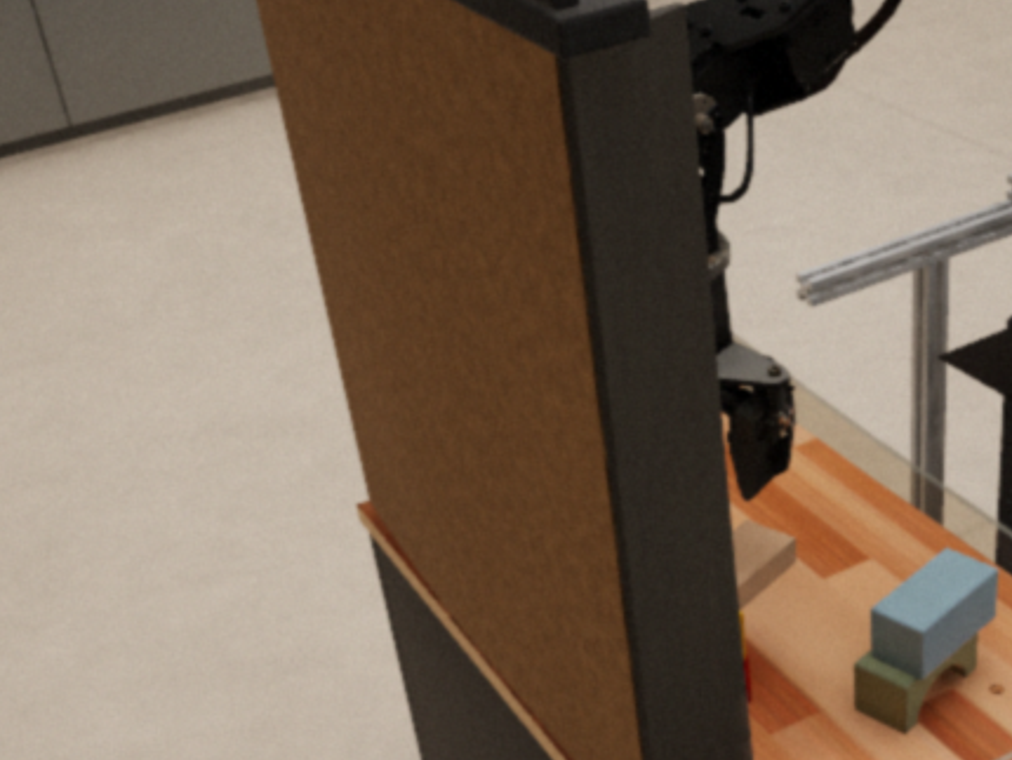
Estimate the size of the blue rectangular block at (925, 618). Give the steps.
True size ≈ 6.9 cm
Edge pixels: (878, 660), (988, 564)
Apparent size = √((988 − 878)² + (660 − 564)²) = 146 px
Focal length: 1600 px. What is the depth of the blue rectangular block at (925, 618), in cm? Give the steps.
Distance from the camera = focal length × true size ÷ apparent size = 1600 × 6.9 ÷ 146 = 75.6 cm
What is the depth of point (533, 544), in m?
0.682
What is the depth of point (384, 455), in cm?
85.7
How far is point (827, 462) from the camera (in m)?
0.934
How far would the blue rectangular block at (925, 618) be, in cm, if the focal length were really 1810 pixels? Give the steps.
Distance from the camera = focal length × true size ÷ apparent size = 1810 × 6.9 ÷ 146 = 85.5 cm
